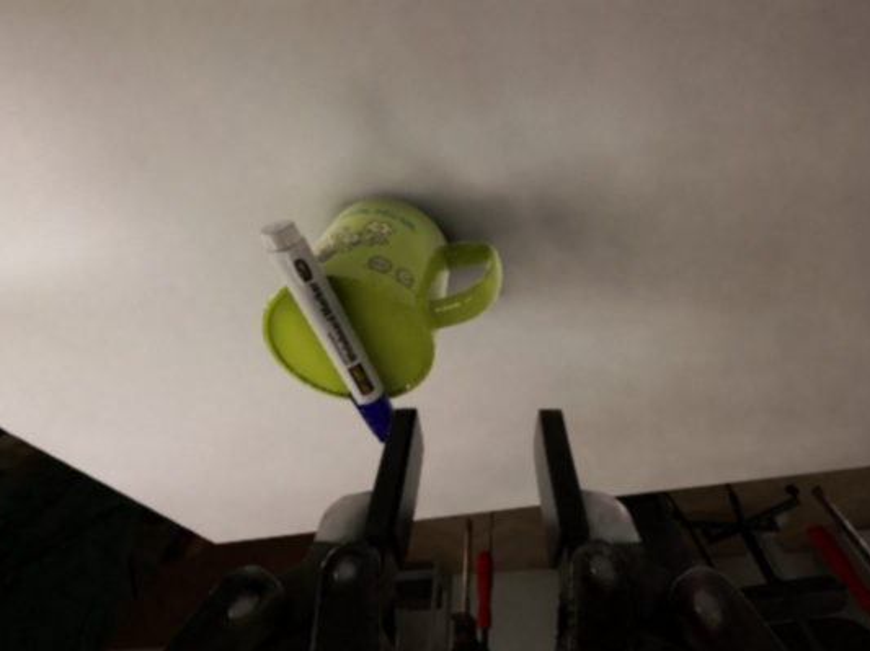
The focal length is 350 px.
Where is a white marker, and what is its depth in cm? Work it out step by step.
Pixel: (358, 376)
Opposite edges: (273, 223), (377, 397)
Span in pixels = sqrt((377 - 273)^2 + (397 - 223)^2) = 203 px
Real span: about 9.4 cm
Depth = focal length * real span / span in pixels = 350 * 9.4 / 203 = 16.2 cm
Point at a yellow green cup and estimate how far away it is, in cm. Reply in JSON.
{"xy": [390, 247], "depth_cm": 18.2}
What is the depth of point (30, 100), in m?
0.193
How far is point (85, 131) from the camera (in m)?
0.202
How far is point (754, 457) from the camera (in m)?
0.416
